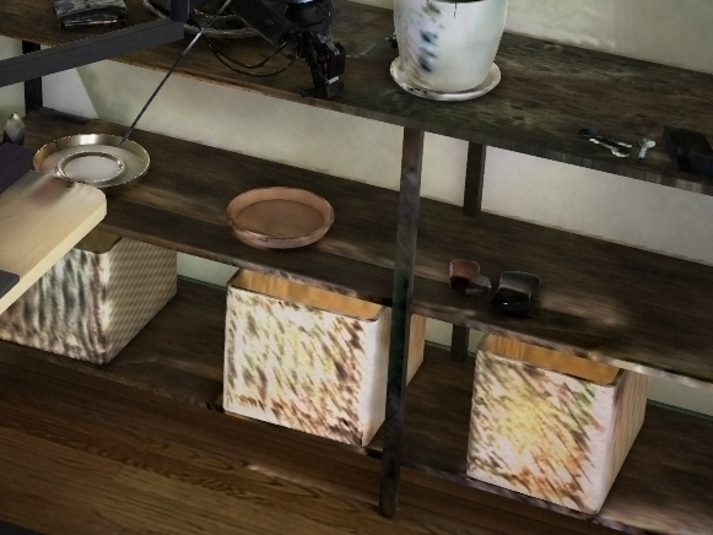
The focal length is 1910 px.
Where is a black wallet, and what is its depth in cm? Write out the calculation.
Position in the image: (97, 12)
Edge pixels: (55, 15), (127, 10)
Span in the image = √((127 − 55)² + (15 − 10)²) = 72 px
True span ≈ 11.5 cm
Distance = focal length × true span ÷ span in the image = 1910 × 11.5 ÷ 72 = 305.1 cm
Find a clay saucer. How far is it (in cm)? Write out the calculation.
Position in the image: (273, 227)
Edge pixels: (227, 217), (333, 217)
Span in the image = 333 − 227 = 106 px
True span ≈ 17.8 cm
Distance = focal length × true span ÷ span in the image = 1910 × 17.8 ÷ 106 = 320.7 cm
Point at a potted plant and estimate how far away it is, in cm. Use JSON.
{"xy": [460, 47], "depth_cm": 280.7}
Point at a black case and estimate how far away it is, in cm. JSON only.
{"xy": [697, 157], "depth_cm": 266.0}
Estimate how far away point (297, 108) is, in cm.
333.9
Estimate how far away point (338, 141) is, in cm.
333.4
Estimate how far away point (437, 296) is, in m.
3.02
